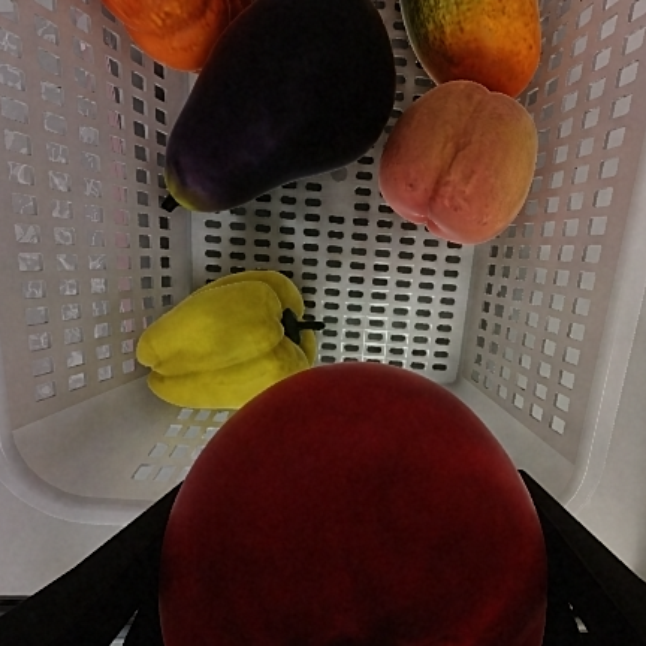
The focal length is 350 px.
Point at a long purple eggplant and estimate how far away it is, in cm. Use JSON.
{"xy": [310, 77], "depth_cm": 14.2}
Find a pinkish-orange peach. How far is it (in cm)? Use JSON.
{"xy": [483, 144], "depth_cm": 14.6}
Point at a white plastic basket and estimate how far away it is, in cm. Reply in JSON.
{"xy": [96, 470], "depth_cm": 16.3}
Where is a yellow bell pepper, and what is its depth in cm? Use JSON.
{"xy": [237, 323], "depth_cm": 16.4}
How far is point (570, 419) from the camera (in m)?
0.16
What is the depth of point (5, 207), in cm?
13.4
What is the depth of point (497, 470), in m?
0.06
